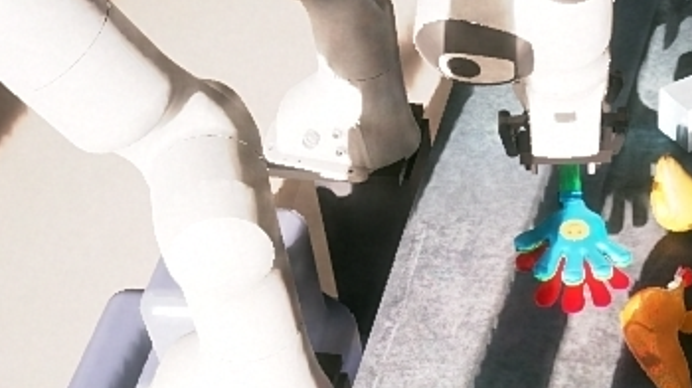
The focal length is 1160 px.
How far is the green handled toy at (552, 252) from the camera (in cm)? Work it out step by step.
Actual size ≈ 10.8 cm
Endpoints: (521, 271), (603, 223)
Apparent size = √((603 − 521)² + (271 − 223)²) = 95 px
Depth = focal length × actual size ÷ apparent size = 1160 × 10.8 ÷ 95 = 131.9 cm
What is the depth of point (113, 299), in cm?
197.7
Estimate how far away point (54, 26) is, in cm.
90.3
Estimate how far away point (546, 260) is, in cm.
128.3
